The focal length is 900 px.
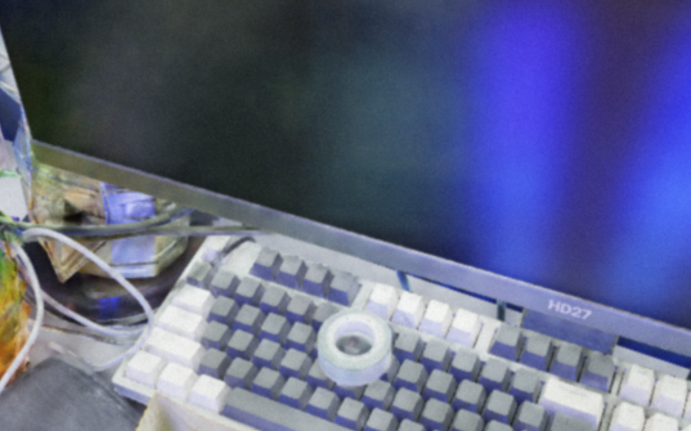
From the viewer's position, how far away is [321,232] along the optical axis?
453mm

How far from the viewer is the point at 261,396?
21.40 inches

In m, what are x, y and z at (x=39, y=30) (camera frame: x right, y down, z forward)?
(-0.151, -0.091, 0.441)

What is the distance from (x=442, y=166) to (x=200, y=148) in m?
0.128

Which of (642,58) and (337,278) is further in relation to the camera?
(337,278)

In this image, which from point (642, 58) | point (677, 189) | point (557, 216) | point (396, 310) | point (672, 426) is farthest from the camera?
point (396, 310)

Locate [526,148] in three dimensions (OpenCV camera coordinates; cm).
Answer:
(7.5, -2.8, 37.5)

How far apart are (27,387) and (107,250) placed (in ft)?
0.344

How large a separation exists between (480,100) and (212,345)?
0.282 meters

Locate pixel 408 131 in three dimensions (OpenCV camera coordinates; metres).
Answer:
(0.027, -0.036, 0.393)

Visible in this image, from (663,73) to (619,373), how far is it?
0.267 meters

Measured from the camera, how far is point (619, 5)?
32.1 centimetres

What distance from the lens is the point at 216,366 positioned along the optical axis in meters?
0.558

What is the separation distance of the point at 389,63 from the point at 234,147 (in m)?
0.103

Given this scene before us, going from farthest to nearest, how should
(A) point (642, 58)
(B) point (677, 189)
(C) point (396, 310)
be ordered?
(C) point (396, 310)
(B) point (677, 189)
(A) point (642, 58)

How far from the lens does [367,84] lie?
38.5 centimetres

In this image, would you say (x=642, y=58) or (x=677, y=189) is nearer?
(x=642, y=58)

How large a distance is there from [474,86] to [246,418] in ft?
0.888

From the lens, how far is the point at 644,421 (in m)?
0.525

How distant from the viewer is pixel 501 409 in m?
0.527

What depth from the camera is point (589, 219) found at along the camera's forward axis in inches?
15.17

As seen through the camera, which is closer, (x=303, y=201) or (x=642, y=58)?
(x=642, y=58)

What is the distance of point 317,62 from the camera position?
388 mm
